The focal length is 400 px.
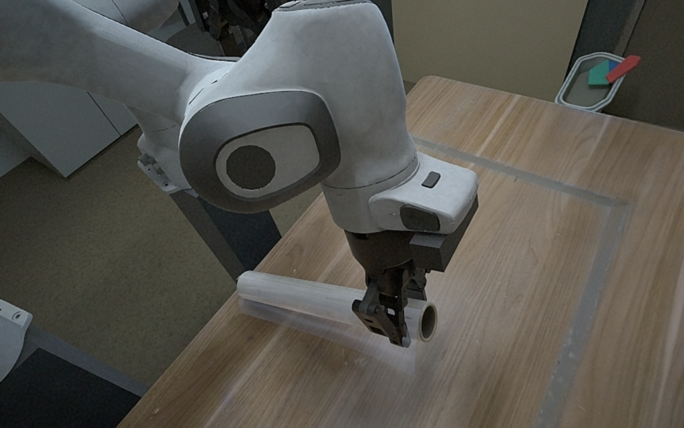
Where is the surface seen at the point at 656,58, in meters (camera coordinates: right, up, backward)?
(1.346, 0.665, -1.702)

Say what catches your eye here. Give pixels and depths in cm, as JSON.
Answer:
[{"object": "grey tub", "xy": [587, 83], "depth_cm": 159.8}]

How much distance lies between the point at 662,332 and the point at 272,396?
1.697ft

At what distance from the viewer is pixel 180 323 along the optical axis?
1.64 meters

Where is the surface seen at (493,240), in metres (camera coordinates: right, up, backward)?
(0.242, -0.042, -0.637)

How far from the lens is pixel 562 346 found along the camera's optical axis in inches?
20.52

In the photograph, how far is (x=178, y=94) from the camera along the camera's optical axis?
0.35 m

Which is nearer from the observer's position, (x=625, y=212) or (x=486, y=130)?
(x=625, y=212)

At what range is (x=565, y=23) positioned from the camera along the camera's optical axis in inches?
67.54

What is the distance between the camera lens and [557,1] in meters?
1.67

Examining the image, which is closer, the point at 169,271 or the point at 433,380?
the point at 433,380

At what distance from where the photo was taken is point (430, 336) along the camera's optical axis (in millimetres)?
443

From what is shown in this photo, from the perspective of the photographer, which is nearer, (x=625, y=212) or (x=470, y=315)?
(x=470, y=315)

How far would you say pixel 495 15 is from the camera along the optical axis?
1.86m

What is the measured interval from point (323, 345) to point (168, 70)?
40.9 cm

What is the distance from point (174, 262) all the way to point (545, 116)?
1.63 meters

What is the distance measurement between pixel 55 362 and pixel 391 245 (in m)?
0.68

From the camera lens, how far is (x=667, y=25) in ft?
5.25
